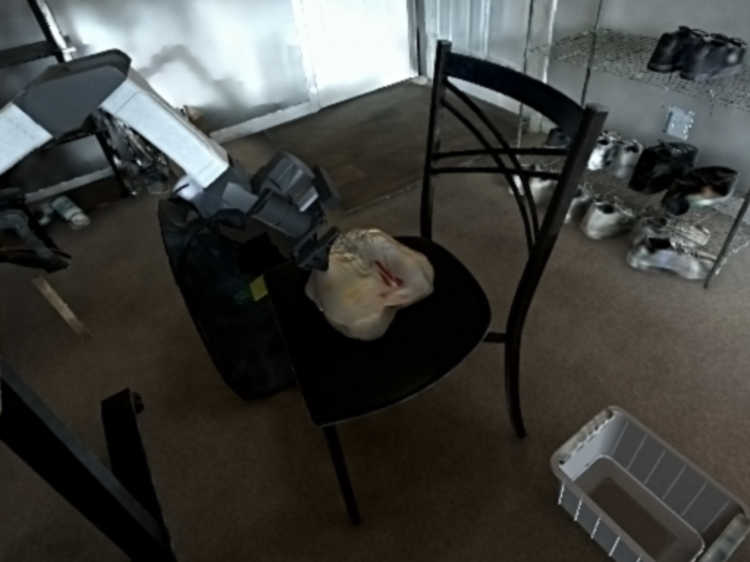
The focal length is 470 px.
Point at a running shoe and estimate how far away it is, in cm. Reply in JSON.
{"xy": [652, 250], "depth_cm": 160.7}
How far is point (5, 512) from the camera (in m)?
1.220
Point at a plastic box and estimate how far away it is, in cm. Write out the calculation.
Pixel: (658, 514)
Endpoints: (606, 550), (680, 454)
Apparent size = √((680 - 606)² + (550 - 454)²) = 121 px
Real size ≈ 25.7 cm
Distance = focal length × real size / apparent size = 470 × 25.7 / 121 = 99.8 cm
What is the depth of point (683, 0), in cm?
173.6
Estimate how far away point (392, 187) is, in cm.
227.6
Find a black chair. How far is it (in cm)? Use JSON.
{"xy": [423, 358], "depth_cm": 89.5}
